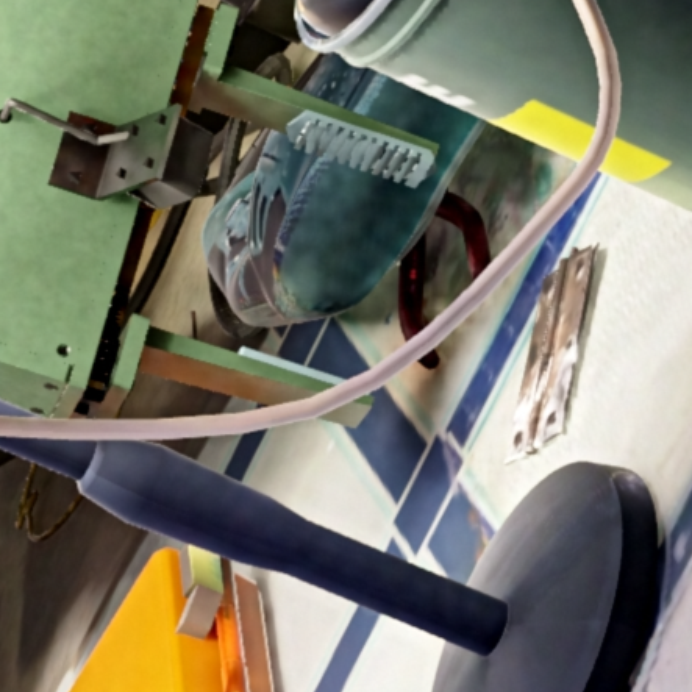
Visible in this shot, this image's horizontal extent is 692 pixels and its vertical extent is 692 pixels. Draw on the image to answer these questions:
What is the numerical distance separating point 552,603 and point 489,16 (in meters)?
0.182

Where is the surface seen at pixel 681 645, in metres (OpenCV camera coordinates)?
(0.100, 0.089, 1.237)

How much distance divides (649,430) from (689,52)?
12.4cm

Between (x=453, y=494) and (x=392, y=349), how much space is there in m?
0.124

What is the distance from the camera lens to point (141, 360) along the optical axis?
4.481 ft

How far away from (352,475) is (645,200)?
8.15 inches

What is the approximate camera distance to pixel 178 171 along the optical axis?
4.379 ft

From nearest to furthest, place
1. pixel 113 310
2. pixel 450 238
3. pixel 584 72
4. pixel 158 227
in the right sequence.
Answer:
pixel 584 72 → pixel 113 310 → pixel 450 238 → pixel 158 227

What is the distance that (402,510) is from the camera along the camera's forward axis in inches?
58.50

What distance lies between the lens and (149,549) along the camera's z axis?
1.731 metres

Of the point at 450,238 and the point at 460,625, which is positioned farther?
the point at 450,238

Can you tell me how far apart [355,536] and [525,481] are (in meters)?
0.140

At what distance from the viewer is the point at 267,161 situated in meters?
1.519

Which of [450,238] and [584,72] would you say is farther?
[450,238]

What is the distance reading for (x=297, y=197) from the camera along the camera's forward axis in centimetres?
148.3

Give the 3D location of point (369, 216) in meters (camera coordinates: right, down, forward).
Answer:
(0.008, -0.046, 1.482)

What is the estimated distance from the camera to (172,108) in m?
1.338

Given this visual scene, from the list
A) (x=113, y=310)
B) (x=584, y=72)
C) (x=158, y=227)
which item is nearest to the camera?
(x=584, y=72)

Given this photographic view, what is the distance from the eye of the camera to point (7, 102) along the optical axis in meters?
1.346

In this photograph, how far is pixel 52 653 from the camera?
179.7 cm

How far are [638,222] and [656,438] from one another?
0.107 metres

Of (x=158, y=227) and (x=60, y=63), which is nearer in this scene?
(x=60, y=63)

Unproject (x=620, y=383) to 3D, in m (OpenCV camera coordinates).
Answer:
(0.090, 0.012, 1.352)
